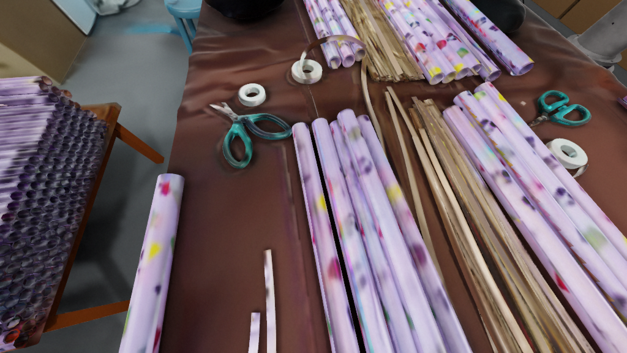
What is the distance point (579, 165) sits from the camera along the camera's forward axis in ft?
0.989

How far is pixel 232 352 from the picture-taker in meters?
0.193

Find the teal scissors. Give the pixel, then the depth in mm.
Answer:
(586, 113), 360 mm

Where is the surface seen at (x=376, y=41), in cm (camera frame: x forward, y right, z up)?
(43.2, 14.8, 31.7)

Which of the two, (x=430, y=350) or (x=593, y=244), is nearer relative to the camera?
(x=430, y=350)

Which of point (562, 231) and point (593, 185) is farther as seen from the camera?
point (593, 185)

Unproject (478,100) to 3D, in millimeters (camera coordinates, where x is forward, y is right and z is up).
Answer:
(342, 307, 142)

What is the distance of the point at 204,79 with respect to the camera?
0.363 m

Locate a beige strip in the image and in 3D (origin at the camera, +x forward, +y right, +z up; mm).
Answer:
(417, 203), at (271, 153, -39)

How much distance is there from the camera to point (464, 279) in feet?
0.761

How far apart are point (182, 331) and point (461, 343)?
0.288m

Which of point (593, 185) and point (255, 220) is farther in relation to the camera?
point (593, 185)

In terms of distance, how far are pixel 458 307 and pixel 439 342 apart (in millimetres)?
69

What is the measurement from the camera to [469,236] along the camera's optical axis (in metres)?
0.237

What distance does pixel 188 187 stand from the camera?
0.880 feet

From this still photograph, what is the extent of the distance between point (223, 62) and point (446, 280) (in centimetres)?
54.0

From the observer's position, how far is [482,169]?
282 millimetres

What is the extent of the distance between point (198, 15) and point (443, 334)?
1.572m

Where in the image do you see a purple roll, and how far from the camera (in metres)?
(365, 294), 0.196 metres

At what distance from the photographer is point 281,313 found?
0.209 metres
